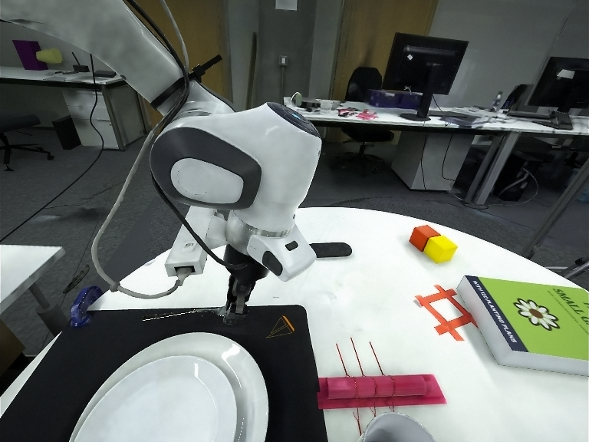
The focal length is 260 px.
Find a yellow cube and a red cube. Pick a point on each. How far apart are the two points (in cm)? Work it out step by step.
Yellow cube: pixel (442, 246), depth ≈ 65.9 cm
Red cube: pixel (421, 241), depth ≈ 70.7 cm
Offset in the image plane ≈ 3.2 cm
Depth offset = 70.7 − 65.9 = 4.8 cm
Distance = √(offset in the image plane² + depth offset²) = √(3.2² + 4.8²) = 5.8 cm
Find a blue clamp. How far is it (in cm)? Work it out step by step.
Position in the image: (82, 298)
Edges: (73, 328), (94, 286)
Size in the image = √((94 − 73)² + (328 − 286)²) = 47 px
Actual size ≈ 8.3 cm
Depth = focal length × actual size / size in the image = 260 × 8.3 / 47 = 45.9 cm
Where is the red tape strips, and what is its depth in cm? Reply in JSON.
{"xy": [442, 329], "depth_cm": 51.7}
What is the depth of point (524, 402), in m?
0.42
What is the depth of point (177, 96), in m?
0.32
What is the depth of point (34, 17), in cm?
22.0
